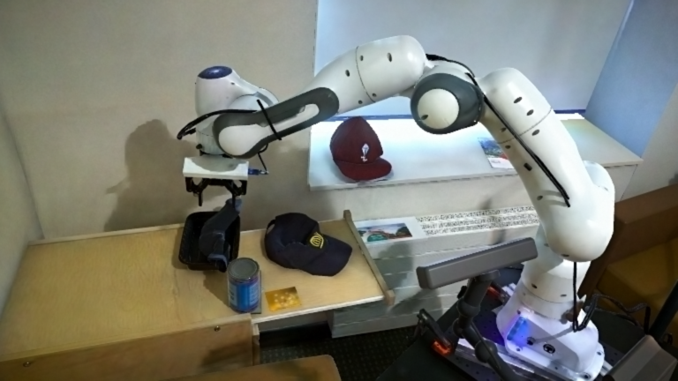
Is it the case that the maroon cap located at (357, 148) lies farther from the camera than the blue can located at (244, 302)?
yes

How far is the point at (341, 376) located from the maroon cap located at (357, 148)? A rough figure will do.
approx 0.9 meters

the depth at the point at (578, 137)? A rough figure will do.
Looks like 2.0 meters.

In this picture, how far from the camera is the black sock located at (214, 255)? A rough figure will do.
1.2 meters from the camera.

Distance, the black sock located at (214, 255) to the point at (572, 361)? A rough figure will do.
Roughly 0.8 meters in a straight line.

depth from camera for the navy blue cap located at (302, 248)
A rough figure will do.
About 1.4 meters.

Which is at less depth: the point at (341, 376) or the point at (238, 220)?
It looks like the point at (238, 220) is nearer.

